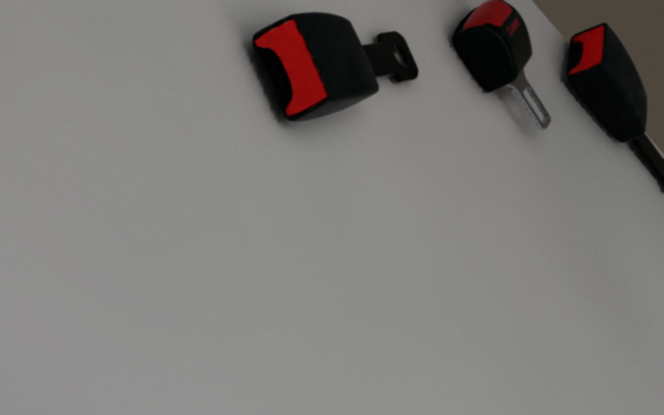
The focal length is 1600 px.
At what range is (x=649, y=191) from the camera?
3.776 feet

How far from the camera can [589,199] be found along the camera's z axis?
3.500 feet

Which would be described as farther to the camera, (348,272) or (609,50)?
(609,50)

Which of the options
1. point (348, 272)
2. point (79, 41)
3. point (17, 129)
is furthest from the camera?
point (348, 272)

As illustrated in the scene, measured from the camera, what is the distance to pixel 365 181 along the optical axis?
85.7cm

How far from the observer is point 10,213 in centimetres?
64.1

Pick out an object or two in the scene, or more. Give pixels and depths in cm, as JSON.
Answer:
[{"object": "black belt extender", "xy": [486, 55], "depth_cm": 98.9}, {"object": "black seat belt buckle", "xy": [605, 89], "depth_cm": 109.9}]

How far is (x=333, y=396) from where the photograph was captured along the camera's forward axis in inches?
29.99

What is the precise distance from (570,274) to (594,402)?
0.086 m

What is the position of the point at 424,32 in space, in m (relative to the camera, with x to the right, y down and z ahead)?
(0.056, -0.106, 0.975)

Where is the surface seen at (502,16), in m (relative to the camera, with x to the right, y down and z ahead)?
(0.106, -0.119, 0.998)

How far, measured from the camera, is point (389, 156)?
2.910 feet

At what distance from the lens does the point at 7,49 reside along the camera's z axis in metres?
0.676

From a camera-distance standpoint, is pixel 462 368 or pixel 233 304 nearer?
pixel 233 304

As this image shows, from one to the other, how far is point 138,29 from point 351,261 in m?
0.163

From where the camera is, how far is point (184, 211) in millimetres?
728

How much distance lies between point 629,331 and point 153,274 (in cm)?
44.0

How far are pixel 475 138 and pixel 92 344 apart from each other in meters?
0.386
